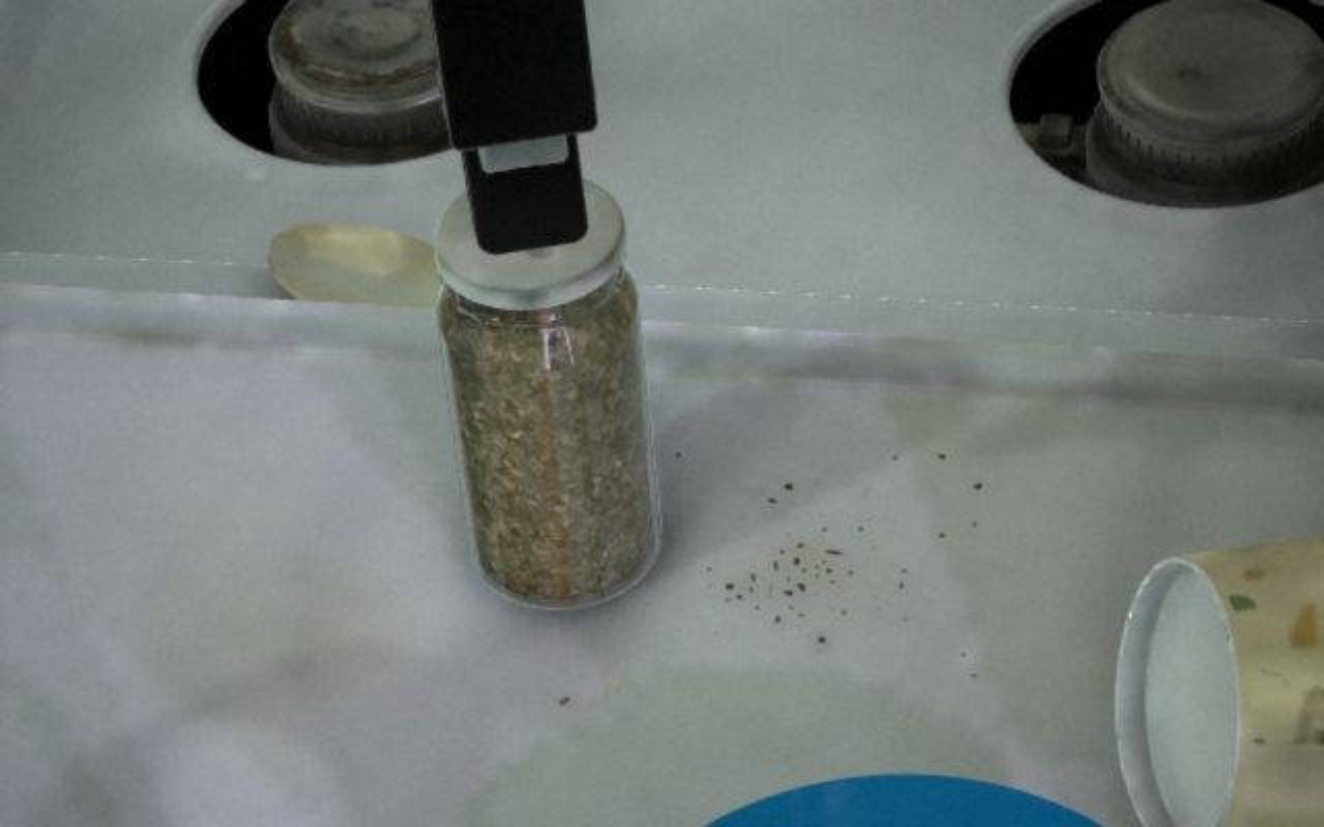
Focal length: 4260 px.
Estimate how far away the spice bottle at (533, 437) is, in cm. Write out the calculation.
Real span ≈ 4.2 cm
Opposite edges: (455, 447), (651, 423)
Span in pixels = √((651 - 455)² + (447 - 423)²) = 197 px
Depth = focal length · real span / span in pixels = 4260 · 4.2 / 197 = 90.8 cm
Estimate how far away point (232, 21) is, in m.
1.294
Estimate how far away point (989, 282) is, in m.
1.094
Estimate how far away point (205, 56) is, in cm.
128.2
